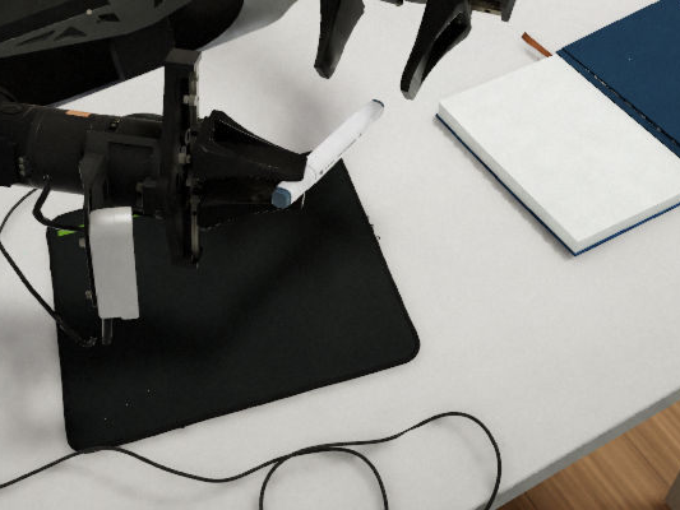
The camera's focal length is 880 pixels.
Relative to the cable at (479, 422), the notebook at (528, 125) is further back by 0.191 metres.
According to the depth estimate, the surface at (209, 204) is 0.587 metres from the camera.
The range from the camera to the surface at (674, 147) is 0.791 metres.
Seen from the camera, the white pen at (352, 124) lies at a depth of 0.647 metres.
